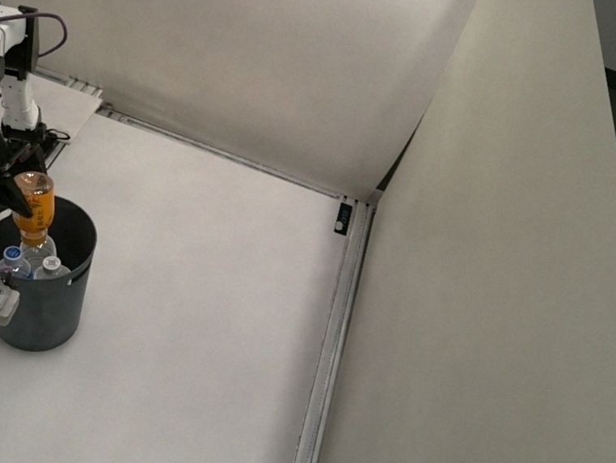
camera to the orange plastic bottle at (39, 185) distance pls I'd say 1.1 m.
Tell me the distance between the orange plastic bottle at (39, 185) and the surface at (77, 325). Best guess: 0.3 m.
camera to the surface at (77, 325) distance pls 1.4 m, roughly.
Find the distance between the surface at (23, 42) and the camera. The depth is 1.3 m.
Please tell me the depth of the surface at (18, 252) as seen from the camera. Close to 1.2 m.
